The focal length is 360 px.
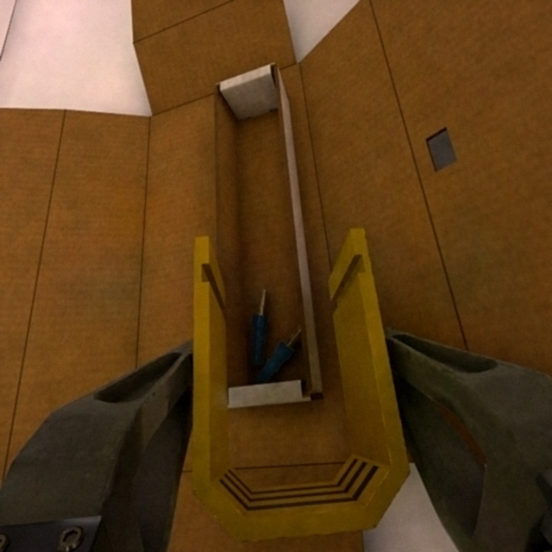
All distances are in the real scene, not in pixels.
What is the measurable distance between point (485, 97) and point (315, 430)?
0.166m

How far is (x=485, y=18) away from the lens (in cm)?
15.9

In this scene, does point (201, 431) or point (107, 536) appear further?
point (201, 431)

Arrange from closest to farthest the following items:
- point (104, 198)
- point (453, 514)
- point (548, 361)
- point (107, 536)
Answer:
point (107, 536) < point (453, 514) < point (548, 361) < point (104, 198)

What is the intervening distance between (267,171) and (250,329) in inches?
4.00

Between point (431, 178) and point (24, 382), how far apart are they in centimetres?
23.9

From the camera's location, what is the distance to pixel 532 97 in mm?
139

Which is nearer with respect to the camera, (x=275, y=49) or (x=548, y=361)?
(x=548, y=361)

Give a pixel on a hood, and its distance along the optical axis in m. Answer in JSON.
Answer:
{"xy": [368, 483], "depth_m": 0.105}

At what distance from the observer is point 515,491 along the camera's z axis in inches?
2.63

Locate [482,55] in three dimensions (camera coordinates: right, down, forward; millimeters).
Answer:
(89, -95, 157)

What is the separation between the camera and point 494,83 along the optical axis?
151mm

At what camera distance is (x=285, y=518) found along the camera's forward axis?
9.4cm

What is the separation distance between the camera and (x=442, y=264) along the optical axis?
153mm

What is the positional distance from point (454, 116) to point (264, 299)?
0.125m

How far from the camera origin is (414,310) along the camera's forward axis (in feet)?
0.521

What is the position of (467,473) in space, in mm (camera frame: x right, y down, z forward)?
(54, 55, 102)

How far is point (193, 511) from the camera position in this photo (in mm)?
172
